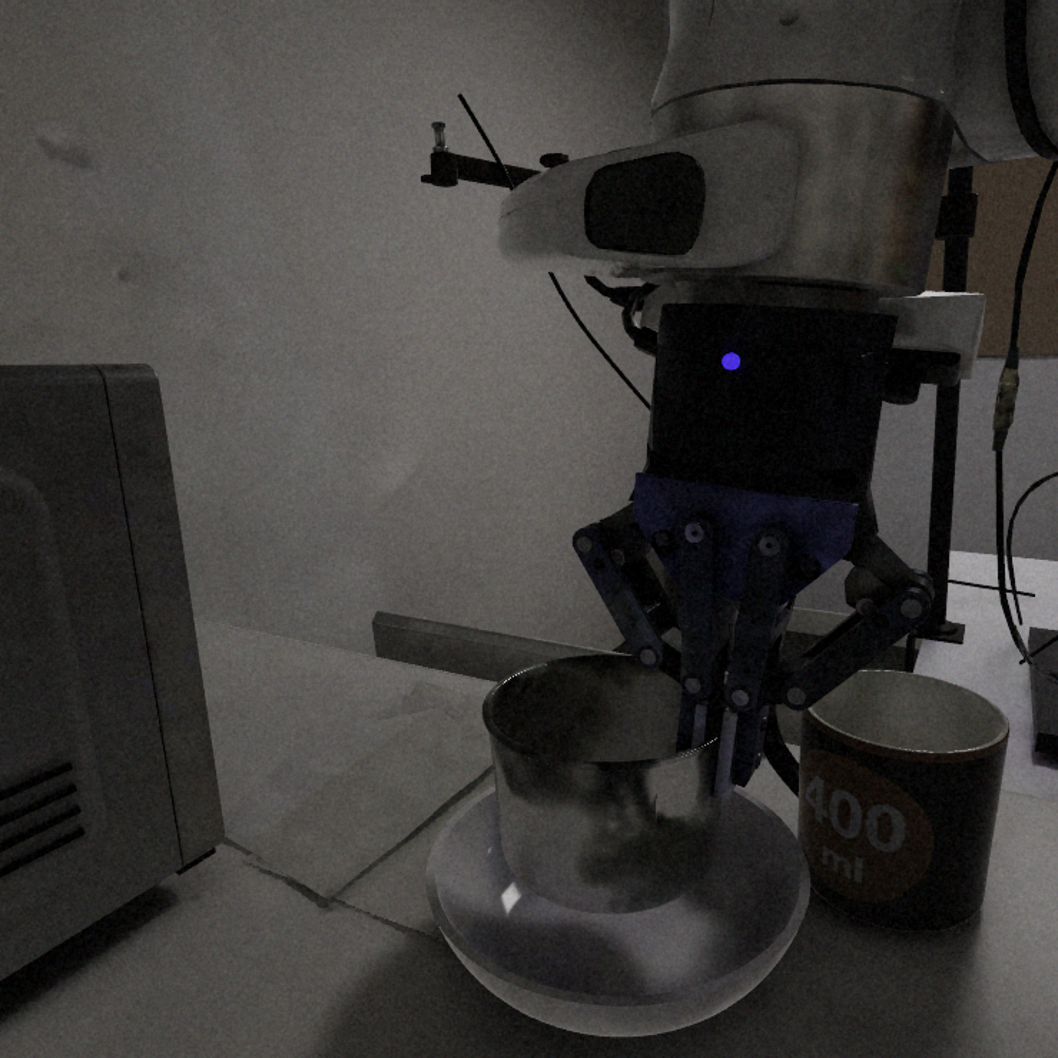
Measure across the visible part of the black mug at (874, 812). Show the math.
Real size: about 12.4 cm
Edges: (859, 919), (896, 671)
Size in the image = sqrt((896 - 859)^2 + (919 - 671)^2) = 251 px
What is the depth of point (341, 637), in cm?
177.3
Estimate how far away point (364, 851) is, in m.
0.402
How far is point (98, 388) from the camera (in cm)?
30.9
